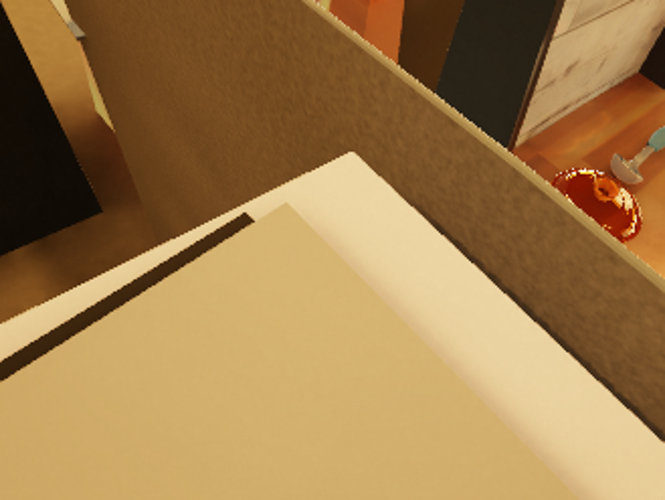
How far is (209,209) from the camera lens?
1.920ft

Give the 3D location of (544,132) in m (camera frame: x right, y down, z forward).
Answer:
(0.211, -0.116, 0.481)

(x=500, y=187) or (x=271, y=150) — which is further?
(x=271, y=150)

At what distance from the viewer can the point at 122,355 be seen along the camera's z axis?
155 millimetres

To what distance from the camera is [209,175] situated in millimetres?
519

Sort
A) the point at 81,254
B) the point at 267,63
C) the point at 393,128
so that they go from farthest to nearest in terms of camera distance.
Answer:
1. the point at 81,254
2. the point at 267,63
3. the point at 393,128

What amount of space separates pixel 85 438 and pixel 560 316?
0.532 feet

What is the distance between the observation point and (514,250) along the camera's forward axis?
8.03 inches

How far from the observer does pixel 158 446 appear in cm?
14.1

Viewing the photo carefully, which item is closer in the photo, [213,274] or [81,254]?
[213,274]

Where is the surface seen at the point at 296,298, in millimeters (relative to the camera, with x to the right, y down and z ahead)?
(-9, 15, 166)

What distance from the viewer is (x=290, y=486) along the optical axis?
13.5cm

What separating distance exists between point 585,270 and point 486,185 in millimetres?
51

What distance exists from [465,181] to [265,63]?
0.15m

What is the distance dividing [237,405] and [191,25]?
302mm

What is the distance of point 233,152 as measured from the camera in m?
0.43

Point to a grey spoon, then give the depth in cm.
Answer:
(621, 169), 42.9 cm

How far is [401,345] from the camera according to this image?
0.16 meters
